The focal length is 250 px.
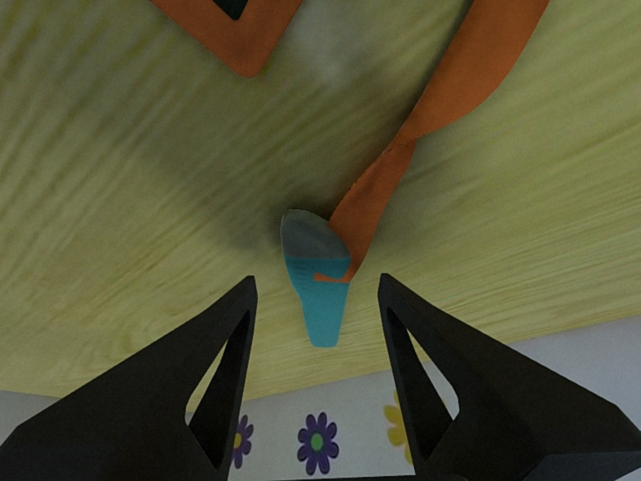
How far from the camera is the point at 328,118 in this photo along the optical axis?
0.085 meters

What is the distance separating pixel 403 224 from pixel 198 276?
0.121 metres

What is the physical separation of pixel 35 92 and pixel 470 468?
0.153 meters

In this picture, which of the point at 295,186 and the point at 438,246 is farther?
the point at 438,246

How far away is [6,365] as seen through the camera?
0.254m

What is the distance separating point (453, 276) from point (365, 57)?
13.5cm

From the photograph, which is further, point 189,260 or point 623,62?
point 189,260

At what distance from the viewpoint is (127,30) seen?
6.7cm

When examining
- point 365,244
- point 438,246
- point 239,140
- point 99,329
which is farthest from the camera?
point 99,329

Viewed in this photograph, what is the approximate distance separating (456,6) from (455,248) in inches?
4.14

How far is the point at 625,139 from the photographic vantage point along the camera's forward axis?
9.4 centimetres

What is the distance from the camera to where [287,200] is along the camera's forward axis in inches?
4.35

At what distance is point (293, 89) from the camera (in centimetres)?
7.8

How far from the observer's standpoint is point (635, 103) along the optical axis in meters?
0.084

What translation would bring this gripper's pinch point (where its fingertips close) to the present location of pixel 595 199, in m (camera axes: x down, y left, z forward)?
(-0.039, -0.127, 0.000)

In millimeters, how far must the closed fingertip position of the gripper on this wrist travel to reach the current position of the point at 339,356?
181

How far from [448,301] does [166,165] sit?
0.619 feet

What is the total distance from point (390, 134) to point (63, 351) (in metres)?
0.330

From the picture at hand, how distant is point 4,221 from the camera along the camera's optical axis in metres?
0.114

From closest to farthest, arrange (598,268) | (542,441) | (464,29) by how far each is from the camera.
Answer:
(542,441) → (464,29) → (598,268)

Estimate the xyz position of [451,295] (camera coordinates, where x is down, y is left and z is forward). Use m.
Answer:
(0.038, -0.092, 0.176)

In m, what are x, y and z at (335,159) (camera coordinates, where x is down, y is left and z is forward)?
(-0.031, -0.006, 0.097)

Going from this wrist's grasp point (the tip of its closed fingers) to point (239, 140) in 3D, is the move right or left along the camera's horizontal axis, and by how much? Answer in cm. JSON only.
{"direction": "left", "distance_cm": 2.8}

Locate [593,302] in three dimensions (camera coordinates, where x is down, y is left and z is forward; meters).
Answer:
(0.047, -0.207, 0.191)

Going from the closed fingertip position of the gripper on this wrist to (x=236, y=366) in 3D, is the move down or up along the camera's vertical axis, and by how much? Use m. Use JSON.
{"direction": "down", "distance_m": 0.026}

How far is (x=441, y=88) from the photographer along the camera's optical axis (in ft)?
0.222

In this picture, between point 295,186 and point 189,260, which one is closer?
point 295,186
